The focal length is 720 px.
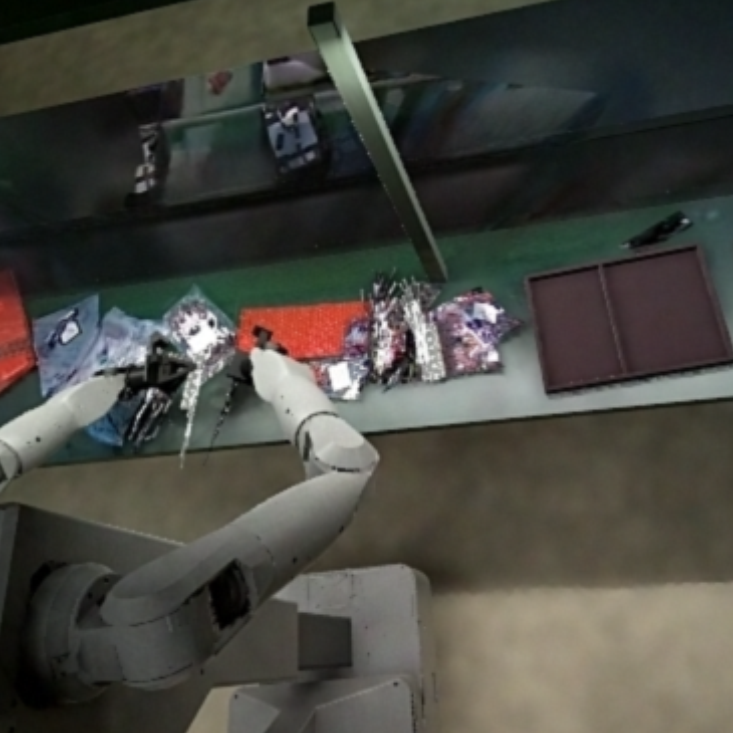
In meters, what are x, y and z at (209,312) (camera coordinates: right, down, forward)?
(-0.402, -0.147, 1.902)

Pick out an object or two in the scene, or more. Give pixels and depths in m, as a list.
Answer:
- bluish-grey bag (59, 350): 2.006 m
- mauve-brown compartment tray (671, 290): 1.554 m
- post (374, 127): 1.206 m

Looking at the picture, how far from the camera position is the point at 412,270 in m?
1.776

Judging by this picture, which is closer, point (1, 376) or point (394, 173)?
point (394, 173)

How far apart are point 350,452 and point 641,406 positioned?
2.272ft

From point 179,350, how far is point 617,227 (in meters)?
1.135

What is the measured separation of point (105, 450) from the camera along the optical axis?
185.8cm

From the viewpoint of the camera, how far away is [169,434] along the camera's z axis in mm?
1818

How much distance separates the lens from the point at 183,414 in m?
1.826

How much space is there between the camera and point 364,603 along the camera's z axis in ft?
6.623

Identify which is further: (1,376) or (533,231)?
(1,376)

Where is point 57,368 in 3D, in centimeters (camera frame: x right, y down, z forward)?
(-81.9, -0.1, 198.9)

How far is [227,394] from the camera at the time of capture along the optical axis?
1.776 meters

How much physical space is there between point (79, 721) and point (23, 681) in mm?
110

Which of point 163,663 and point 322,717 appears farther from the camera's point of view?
point 322,717

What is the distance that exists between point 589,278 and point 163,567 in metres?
1.137

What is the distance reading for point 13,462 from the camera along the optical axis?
146.1cm

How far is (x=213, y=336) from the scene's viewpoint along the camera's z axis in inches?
73.76
